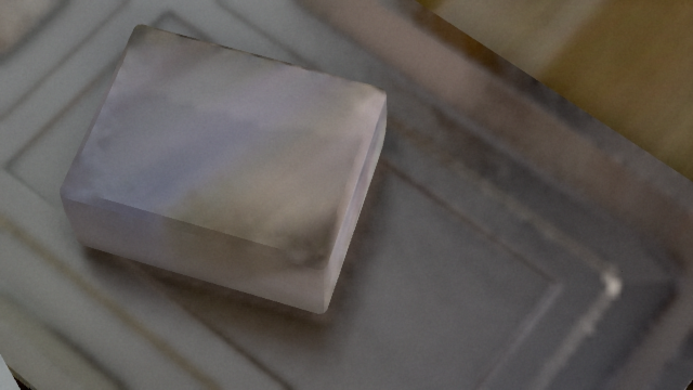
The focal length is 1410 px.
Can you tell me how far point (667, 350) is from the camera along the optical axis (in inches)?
19.21

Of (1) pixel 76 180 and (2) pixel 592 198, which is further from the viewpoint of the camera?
(2) pixel 592 198

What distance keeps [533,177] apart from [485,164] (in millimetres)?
19

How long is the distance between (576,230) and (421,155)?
0.213 ft

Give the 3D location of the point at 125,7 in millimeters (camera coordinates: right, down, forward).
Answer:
(-89, -76, 568)

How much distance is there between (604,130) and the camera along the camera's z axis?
526 millimetres

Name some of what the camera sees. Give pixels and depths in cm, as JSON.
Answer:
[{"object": "small carton", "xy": [195, 155], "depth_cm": 48.8}]

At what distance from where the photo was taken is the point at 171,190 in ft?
1.579

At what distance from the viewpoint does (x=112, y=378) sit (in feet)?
1.624

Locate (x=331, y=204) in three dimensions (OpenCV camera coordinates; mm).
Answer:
(-5, 3, 480)

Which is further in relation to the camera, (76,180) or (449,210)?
(449,210)

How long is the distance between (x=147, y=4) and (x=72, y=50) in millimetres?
36

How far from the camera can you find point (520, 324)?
1.663ft

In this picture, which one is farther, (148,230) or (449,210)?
(449,210)

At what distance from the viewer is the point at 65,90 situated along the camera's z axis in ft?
1.801

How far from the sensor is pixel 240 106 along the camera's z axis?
497mm

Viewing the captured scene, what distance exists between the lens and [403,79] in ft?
1.819

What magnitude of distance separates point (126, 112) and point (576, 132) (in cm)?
16.6
